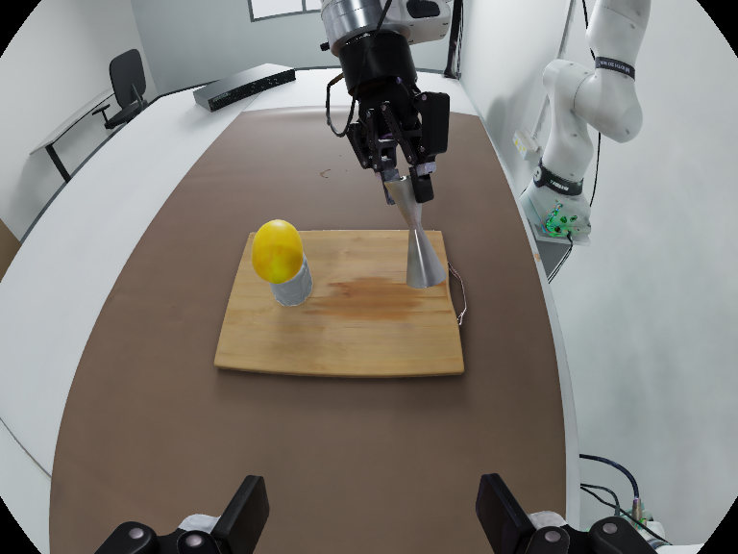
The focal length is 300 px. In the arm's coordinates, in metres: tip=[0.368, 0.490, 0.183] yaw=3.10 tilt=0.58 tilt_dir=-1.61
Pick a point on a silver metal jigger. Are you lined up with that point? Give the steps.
Silver metal jigger: pixel (425, 268)
Where the gripper would land: (371, 467)
Error right in the image ≈ 0.058 m
Error up in the image ≈ 0.198 m
Image right, in the arm's axes = (cos(yaw), sin(yaw)) = (cos(3.10), sin(3.10)) = (-0.999, 0.042)
Image up, in the arm's axes = (-sin(yaw), cos(yaw)) = (-0.042, -0.999)
Move = error right × image right + error up × image up = 0.058 × (-0.999, 0.042) + 0.198 × (-0.042, -0.999) = (-0.066, -0.195) m
Target = tip + move = (0.368, 0.490) + (-0.066, -0.195) = (0.302, 0.295) m
Length of the move = √((-0.066)² + (-0.195)²) = 0.206 m
Lined up (within 0.02 m)? 0.206 ≥ 0.02, so no
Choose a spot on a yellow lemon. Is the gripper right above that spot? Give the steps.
Yellow lemon: pixel (281, 259)
Where the gripper would land: (371, 467)
Error right in the image ≈ -0.099 m
Error up in the image ≈ 0.210 m
Image right, in the arm's axes = (cos(yaw), sin(yaw)) = (cos(3.10), sin(3.10)) = (-0.999, 0.042)
Image up, in the arm's axes = (-sin(yaw), cos(yaw)) = (-0.042, -0.999)
Move = error right × image right + error up × image up = -0.099 × (-0.999, 0.042) + 0.210 × (-0.042, -0.999) = (0.090, -0.214) m
Target = tip + move = (0.368, 0.490) + (0.090, -0.214) = (0.458, 0.276) m
Length of the move = √(0.090² + (-0.214)²) = 0.232 m
Lined up (within 0.02 m)? 0.232 ≥ 0.02, so no
